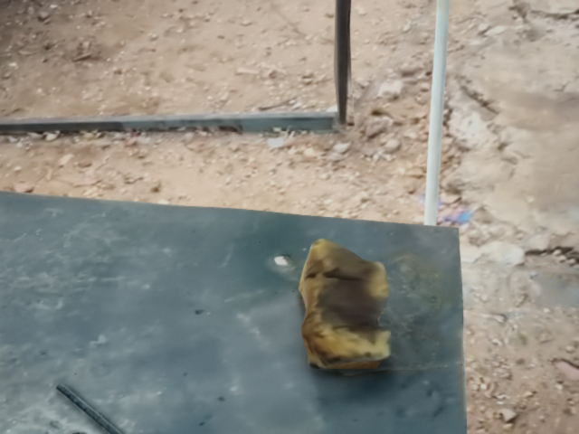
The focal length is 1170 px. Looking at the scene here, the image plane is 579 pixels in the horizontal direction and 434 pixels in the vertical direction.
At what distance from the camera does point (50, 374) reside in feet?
3.90

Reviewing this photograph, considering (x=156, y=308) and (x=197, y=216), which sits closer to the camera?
(x=156, y=308)

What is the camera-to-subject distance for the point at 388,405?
116.7 centimetres

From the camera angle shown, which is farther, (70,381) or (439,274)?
(439,274)

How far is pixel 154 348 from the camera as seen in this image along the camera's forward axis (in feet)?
4.01

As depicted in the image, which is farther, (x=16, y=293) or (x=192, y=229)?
(x=192, y=229)

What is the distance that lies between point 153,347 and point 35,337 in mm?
125

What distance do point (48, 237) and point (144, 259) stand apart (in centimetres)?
12.0

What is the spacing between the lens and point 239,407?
1.16 metres

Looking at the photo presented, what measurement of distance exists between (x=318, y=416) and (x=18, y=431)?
11.48 inches

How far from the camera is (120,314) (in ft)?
4.14

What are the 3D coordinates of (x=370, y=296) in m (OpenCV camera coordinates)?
(0.084, 0.082, 1.211)

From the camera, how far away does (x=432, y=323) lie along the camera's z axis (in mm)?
1260

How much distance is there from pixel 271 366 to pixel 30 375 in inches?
9.66

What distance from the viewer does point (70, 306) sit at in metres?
1.27

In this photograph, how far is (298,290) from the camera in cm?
129.6

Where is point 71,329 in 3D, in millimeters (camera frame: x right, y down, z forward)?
(-231, 119, 1241)

